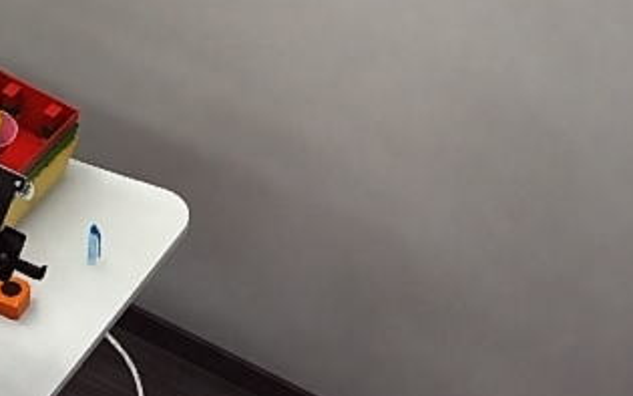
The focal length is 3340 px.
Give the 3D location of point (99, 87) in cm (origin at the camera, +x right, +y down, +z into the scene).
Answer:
(-30.2, -15.4, 464.0)

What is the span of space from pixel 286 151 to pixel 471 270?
0.979ft

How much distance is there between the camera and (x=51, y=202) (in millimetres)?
4180

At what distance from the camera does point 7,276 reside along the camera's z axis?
12.566ft

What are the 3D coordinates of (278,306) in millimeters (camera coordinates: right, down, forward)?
(-54, 154, 4732)

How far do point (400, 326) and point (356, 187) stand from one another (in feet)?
0.783

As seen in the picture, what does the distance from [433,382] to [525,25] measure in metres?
0.702

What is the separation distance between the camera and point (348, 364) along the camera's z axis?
4731 millimetres

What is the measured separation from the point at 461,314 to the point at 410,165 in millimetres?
250

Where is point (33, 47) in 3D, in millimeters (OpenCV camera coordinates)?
(-396, -211, 4661)

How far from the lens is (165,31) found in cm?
449.9

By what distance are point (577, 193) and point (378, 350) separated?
0.514 m

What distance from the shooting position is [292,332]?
4752 mm

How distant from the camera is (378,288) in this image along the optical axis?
15.083 ft

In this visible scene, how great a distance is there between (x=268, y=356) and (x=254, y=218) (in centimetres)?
26.5

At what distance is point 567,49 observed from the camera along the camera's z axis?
4.139 meters

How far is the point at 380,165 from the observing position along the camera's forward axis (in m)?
4.444

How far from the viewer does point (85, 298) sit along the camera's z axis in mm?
4072
